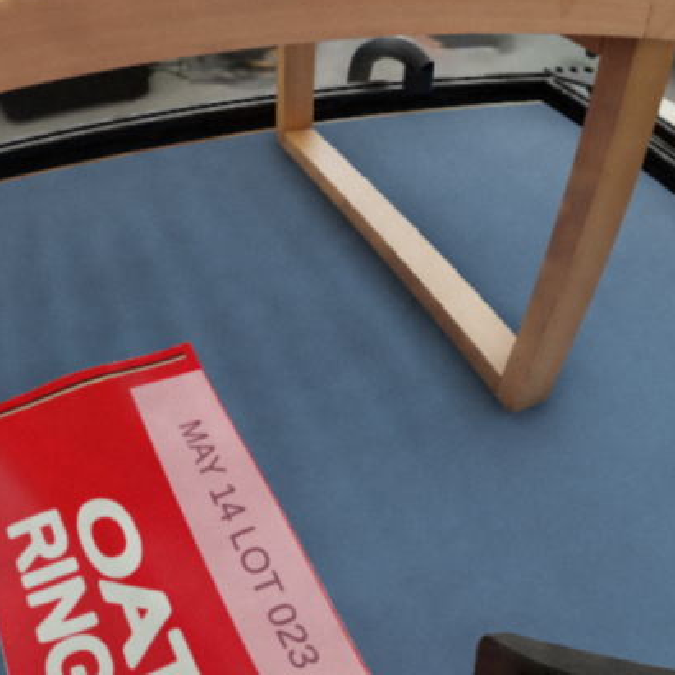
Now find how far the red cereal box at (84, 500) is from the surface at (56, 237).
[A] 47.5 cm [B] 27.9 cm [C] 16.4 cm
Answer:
B
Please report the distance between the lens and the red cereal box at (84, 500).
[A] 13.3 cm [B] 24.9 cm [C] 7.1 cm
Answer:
C
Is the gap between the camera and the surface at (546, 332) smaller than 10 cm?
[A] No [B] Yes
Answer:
A
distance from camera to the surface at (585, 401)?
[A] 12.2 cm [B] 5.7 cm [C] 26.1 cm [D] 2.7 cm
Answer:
C
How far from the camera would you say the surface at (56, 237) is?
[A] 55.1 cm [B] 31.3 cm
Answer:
B
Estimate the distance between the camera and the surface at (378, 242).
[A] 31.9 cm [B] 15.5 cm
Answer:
A
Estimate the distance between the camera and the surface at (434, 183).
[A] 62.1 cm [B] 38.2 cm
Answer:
B
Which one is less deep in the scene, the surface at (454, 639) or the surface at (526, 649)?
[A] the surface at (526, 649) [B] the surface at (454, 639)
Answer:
A
